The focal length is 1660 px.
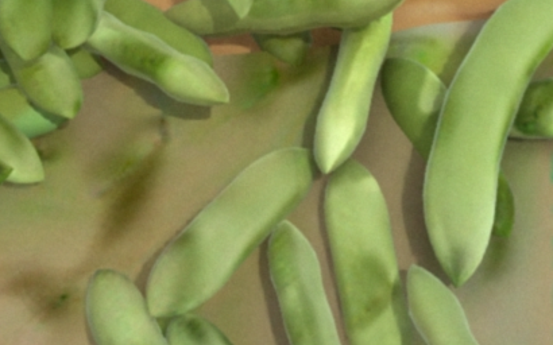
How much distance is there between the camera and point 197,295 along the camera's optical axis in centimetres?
30.6

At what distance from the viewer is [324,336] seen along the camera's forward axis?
0.30 metres

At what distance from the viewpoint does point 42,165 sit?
0.34 m

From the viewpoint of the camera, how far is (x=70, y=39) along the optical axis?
1.103 ft

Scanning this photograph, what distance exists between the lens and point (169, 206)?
0.33m

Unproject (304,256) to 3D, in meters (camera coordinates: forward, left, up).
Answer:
(0.313, -0.005, -0.016)

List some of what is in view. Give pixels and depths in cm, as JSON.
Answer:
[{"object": "pod", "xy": [471, 112], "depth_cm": 32.1}]

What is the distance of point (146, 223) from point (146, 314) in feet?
0.10

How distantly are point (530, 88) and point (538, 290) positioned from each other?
43 mm

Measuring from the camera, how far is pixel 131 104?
0.35 meters

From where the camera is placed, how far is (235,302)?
31.8cm

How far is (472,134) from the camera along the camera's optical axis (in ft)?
1.05

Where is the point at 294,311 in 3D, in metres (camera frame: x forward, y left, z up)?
(0.304, -0.003, -0.026)
